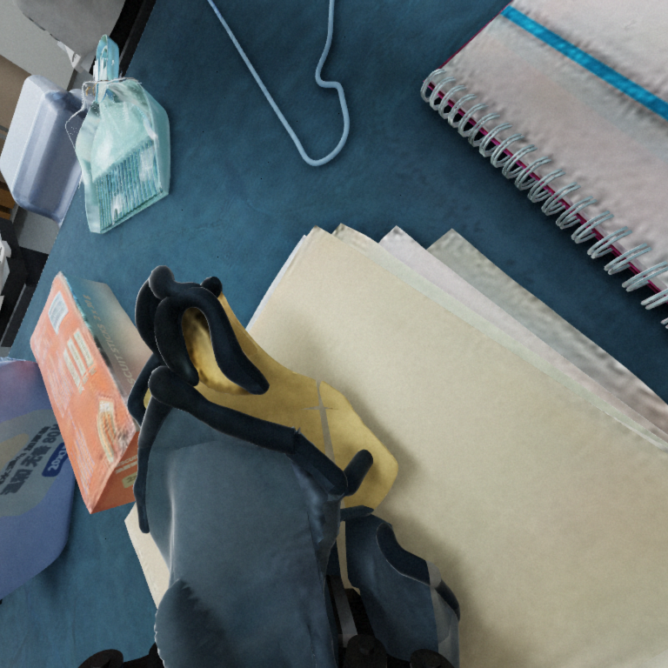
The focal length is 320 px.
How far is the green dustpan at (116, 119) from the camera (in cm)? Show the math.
Physical span: about 19.9 cm
Edge pixels: (109, 37), (126, 220)
Span in pixels = sqrt((126 - 109)^2 + (220 - 37)^2) = 184 px
Depth = focal length * physical span / span in pixels = 320 * 19.9 / 184 = 34.6 cm
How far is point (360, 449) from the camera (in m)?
0.140
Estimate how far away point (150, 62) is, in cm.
38.1
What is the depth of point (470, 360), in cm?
14.1
